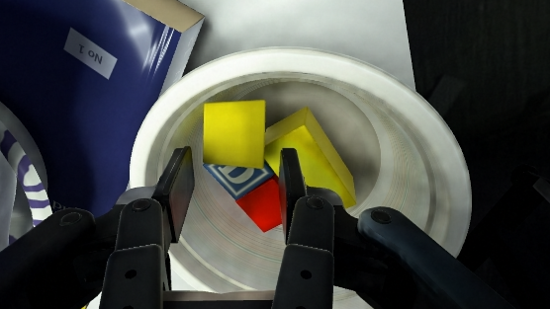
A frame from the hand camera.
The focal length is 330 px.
> 6 centimeters wide hole, the yellow cube @ (225, 139) pass or not
[A] No
[B] Yes
[B]
> Estimate how far from the lens the yellow cube @ (225, 139) is.
[A] 4.1 centimeters
[B] 14.6 centimeters
[C] 27.5 centimeters
[D] 7.8 centimeters
[B]
